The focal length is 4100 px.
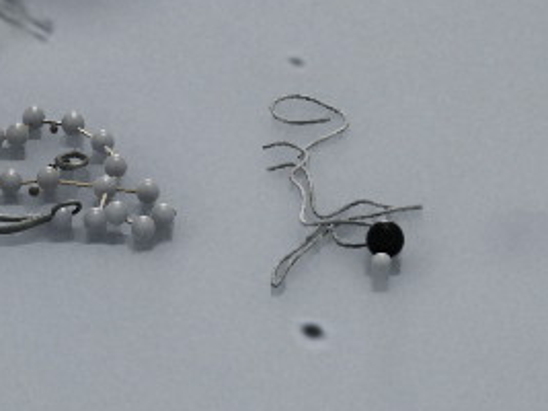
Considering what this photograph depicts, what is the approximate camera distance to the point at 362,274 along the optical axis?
2.238 feet

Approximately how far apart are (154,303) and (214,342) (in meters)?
0.015

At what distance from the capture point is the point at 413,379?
0.659 meters

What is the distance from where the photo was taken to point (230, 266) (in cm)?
68.4

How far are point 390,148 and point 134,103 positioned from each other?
0.047 metres

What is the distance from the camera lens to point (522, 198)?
70.0 cm

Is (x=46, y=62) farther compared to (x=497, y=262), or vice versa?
(x=46, y=62)

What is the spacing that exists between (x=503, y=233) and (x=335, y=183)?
32 millimetres

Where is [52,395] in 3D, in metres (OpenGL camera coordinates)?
(-0.035, -0.030, -0.656)

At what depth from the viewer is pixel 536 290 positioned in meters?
0.678

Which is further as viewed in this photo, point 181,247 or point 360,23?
point 360,23

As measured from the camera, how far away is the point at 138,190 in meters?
0.696

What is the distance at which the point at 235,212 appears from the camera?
27.42 inches

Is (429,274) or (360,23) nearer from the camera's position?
(429,274)

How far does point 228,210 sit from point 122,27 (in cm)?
6.1

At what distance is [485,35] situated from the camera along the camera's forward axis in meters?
0.741

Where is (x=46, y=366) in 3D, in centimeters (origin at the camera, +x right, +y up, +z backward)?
(-3.7, -2.6, -66.2)

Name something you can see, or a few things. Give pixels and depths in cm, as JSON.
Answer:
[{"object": "grey beaded jewellery", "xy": [146, 229], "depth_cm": 68.6}, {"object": "small black earring", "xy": [378, 239], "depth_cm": 68.0}]
